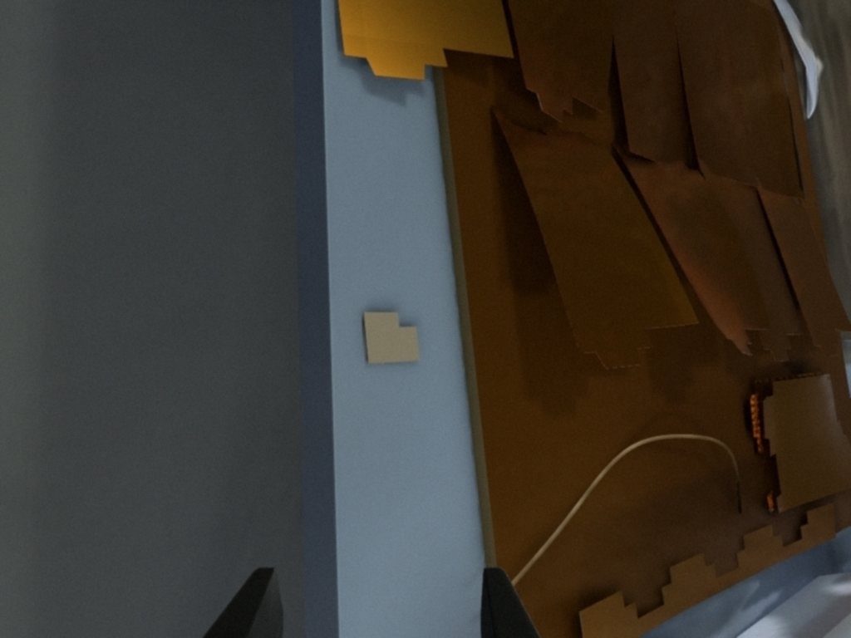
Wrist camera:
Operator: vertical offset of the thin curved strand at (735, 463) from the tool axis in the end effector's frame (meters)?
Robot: down 0.185
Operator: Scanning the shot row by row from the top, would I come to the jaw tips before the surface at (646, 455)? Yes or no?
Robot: No
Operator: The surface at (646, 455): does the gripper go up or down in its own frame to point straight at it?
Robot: down
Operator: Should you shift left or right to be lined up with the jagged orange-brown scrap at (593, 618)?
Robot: right
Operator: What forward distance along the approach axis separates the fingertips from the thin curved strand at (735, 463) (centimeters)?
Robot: 23.2
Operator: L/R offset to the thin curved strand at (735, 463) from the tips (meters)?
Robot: right 0.184
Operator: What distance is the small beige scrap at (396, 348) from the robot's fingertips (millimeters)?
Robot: 173
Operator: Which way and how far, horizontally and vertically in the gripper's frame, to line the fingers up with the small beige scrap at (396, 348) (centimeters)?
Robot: left 0.4 / down 5.9
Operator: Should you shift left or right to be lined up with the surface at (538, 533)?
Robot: right
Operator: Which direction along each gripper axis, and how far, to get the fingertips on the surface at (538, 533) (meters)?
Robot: right 0.057 / down 0.145 / forward 0.145
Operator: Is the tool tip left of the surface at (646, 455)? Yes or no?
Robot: Yes
